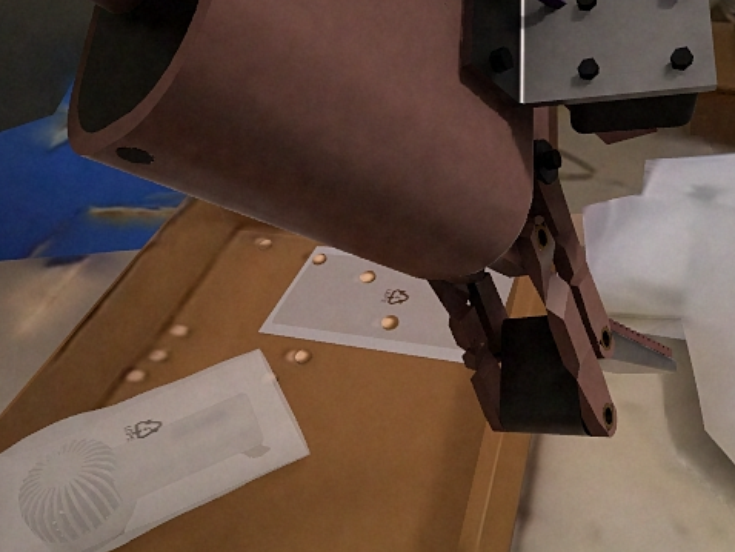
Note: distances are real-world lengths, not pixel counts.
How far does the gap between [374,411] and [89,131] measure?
350 millimetres

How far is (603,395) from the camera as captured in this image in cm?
15.3

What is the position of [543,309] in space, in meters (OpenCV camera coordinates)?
(0.118, 0.022, 0.431)

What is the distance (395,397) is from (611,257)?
0.585ft

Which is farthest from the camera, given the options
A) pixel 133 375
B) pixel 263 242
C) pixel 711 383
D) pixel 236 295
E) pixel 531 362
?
pixel 263 242

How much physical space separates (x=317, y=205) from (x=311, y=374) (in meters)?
0.37

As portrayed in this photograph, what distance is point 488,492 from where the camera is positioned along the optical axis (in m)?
0.31

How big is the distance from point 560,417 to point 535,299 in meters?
0.27

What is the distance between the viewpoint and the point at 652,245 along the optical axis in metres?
0.44

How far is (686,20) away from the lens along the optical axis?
0.12 metres

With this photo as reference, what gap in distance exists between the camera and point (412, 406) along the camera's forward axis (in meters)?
0.42

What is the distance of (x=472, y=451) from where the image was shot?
0.38 m

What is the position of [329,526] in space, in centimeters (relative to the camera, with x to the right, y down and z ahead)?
(-2.2, 14.2, 36.9)

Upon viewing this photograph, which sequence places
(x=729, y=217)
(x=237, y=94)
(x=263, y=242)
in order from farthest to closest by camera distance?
(x=263, y=242) → (x=729, y=217) → (x=237, y=94)

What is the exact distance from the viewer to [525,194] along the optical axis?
0.422ft

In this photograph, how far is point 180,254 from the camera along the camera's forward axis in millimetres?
575

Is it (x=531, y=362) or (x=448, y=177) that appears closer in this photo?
(x=448, y=177)

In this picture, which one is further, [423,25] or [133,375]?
[133,375]

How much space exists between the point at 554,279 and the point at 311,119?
0.266ft

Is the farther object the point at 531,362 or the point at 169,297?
the point at 169,297

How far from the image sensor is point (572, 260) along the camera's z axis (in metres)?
0.15

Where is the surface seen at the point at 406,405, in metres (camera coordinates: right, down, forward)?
(0.025, 0.084, 0.419)

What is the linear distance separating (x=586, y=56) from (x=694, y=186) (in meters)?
0.39
